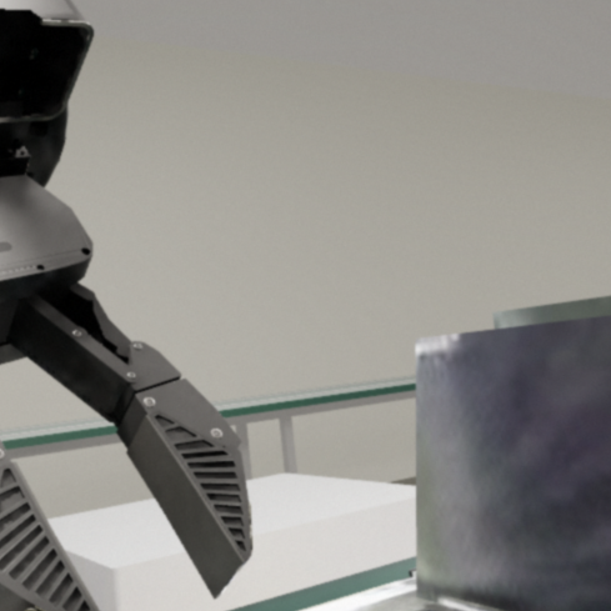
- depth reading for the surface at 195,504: 30 cm
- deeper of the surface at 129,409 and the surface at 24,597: The surface at 129,409
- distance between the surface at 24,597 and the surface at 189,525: 7 cm
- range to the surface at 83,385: 33 cm
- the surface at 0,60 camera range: 32 cm
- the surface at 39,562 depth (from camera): 26 cm
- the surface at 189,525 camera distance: 31 cm
